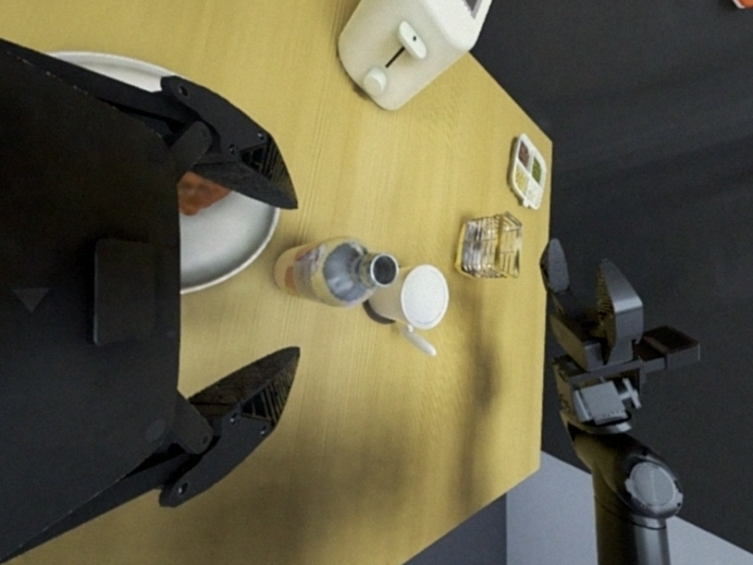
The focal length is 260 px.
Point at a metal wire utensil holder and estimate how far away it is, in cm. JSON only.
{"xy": [476, 233], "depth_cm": 58.0}
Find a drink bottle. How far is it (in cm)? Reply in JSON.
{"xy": [349, 266], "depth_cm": 20.3}
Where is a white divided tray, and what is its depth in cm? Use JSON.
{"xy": [526, 168], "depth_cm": 70.9}
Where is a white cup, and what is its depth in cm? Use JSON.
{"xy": [417, 298], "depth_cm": 34.2}
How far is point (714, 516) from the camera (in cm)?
93.7
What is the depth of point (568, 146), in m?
1.02
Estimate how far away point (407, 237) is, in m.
0.46
